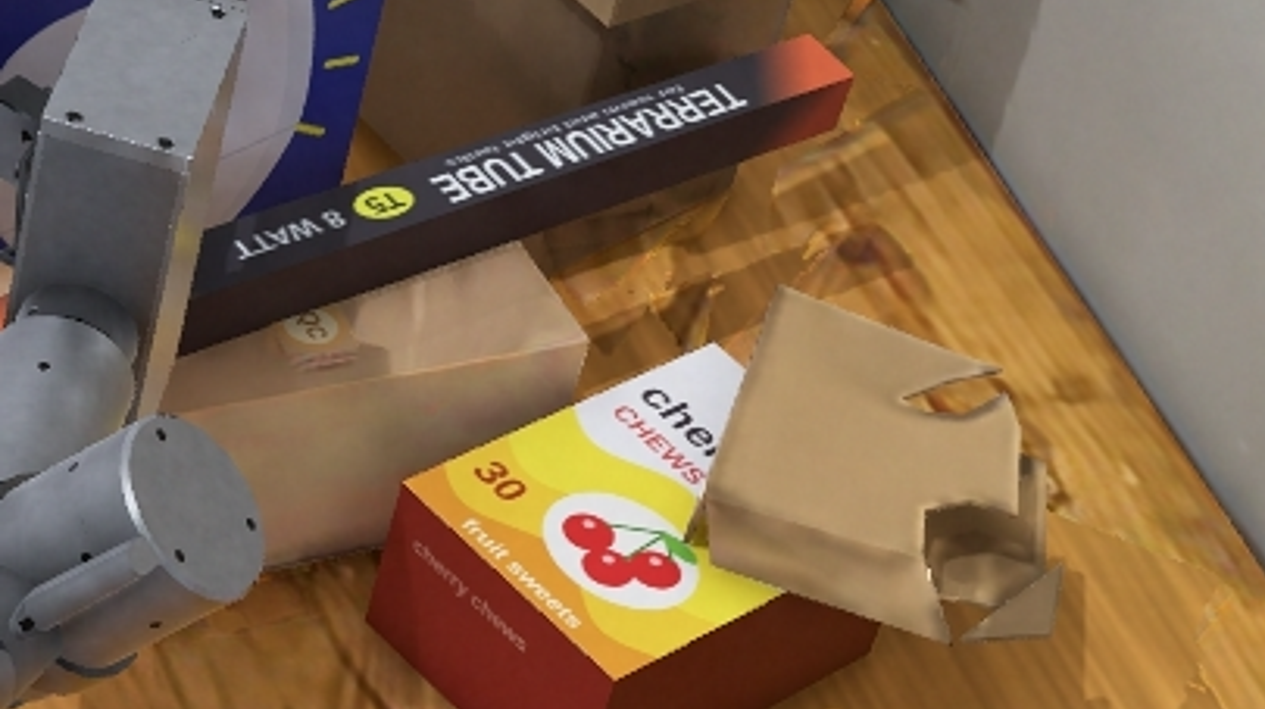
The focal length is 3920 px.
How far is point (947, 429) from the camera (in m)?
1.407
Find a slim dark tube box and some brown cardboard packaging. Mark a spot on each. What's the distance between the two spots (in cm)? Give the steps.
Slim dark tube box: pixel (320, 254), depth ≈ 134.6 cm
Brown cardboard packaging: pixel (844, 451), depth ≈ 138.0 cm
Offset in the image plane ≈ 19.1 cm
Depth offset = 138.0 − 134.6 = 3.4 cm
Total distance = √(offset in the image plane² + depth offset²) = √(19.1² + 3.4²) = 19.4 cm
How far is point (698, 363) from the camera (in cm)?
144.0
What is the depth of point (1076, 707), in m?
1.467
